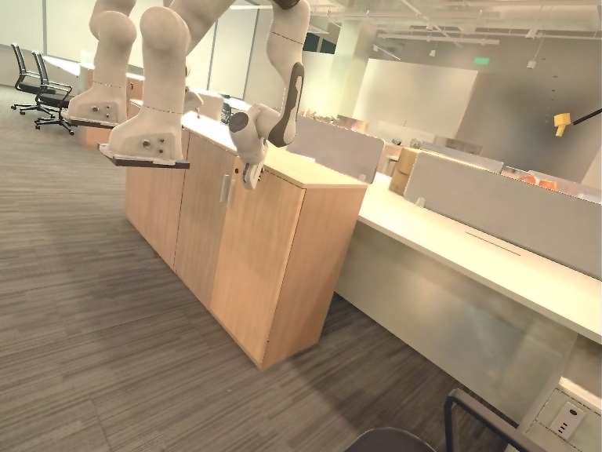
**Question:** For this image, determine the depth of point x=316, y=264.
**Answer:** 147 cm

**Question:** If you measured straight from the chair @ x=465, y=404 to point x=342, y=201 with a ruler, what would you get?
**Answer:** 83 cm

**Question:** Assess if the wooden panel @ x=258, y=231 is at a larger distance from the camera than the chair @ x=465, y=404.
**Answer:** yep

**Question:** What's the depth of point x=201, y=209 in this frame?
**Answer:** 174 cm

**Question:** How far is point x=217, y=165 from me, looking through this camera?
**Answer:** 160 cm

**Question:** I need to know which of point x=404, y=191 and point x=395, y=224 is farther from the camera.
**Answer:** point x=404, y=191

**Question:** Find the distance between point x=342, y=201 and the camera.
**Answer:** 141 cm

**Question:** How far from the camera would you say point x=364, y=276 is?
**Answer:** 212 cm

